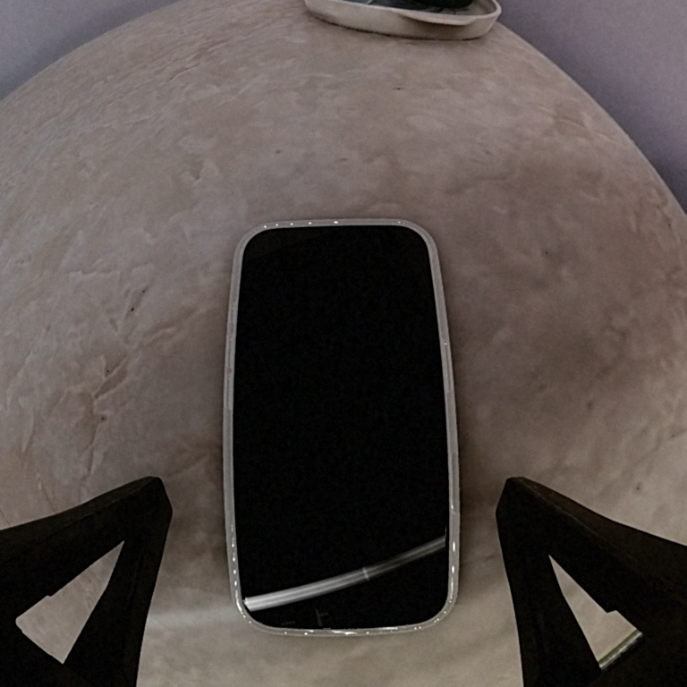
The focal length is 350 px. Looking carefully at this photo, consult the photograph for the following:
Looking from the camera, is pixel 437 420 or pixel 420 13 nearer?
pixel 437 420

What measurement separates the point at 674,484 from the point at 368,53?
326 millimetres

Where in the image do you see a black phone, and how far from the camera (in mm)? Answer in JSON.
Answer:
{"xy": [379, 518], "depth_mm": 99}

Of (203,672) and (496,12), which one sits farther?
(496,12)

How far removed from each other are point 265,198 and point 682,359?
234mm

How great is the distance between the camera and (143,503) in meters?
0.071

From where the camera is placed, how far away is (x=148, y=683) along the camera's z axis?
8.2 cm

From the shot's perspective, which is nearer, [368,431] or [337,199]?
[368,431]

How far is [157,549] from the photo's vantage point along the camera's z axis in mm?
74

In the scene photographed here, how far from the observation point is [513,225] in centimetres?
14.2

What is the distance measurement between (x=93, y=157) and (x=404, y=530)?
0.262m

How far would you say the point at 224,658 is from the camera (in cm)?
9.0

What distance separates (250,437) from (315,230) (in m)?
0.078

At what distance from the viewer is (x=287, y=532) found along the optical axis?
97 mm

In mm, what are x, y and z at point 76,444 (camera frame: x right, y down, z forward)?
(-115, 43, 113)

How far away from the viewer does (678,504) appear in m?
0.103

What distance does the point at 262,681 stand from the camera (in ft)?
0.288

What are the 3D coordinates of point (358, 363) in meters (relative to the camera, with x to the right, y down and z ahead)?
(0.005, 0.007, 0.112)
